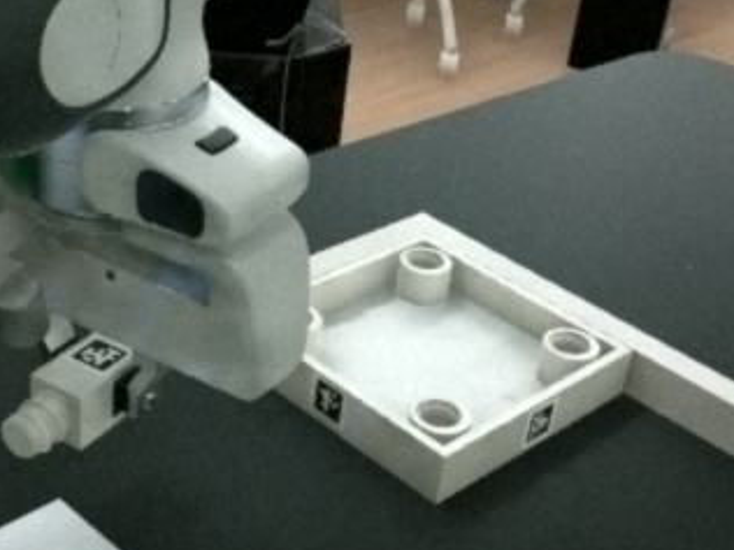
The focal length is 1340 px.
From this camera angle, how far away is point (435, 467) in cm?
67.0

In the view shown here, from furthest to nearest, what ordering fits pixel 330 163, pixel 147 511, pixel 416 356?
1. pixel 330 163
2. pixel 416 356
3. pixel 147 511

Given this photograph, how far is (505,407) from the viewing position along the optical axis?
74.6 cm

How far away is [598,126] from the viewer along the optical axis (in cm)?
111.6

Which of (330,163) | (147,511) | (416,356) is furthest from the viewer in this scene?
(330,163)

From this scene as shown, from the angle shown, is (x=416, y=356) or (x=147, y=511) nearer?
(x=147, y=511)

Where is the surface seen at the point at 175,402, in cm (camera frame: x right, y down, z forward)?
(-10.5, 7.0, 72.6)

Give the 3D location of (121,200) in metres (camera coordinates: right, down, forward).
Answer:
(-0.097, -0.029, 0.524)

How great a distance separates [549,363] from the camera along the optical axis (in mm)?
761

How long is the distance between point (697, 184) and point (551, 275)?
20.7 cm

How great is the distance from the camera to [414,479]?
2.245 feet

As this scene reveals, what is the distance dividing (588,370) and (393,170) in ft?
1.005

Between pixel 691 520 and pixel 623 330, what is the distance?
0.135 m

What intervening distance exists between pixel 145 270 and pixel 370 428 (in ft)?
0.607

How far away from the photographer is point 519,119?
1.110 m

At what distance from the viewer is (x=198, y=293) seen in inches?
21.72

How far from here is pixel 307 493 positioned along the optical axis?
67.5 cm

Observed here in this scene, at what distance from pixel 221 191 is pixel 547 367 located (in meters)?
0.309

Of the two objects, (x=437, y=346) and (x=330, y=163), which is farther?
(x=330, y=163)

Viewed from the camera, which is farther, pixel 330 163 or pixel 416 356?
pixel 330 163

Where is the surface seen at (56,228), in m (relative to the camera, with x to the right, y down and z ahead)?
(-0.136, -0.020, 0.579)

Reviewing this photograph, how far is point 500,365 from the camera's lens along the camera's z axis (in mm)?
782

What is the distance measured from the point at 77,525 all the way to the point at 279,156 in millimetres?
217
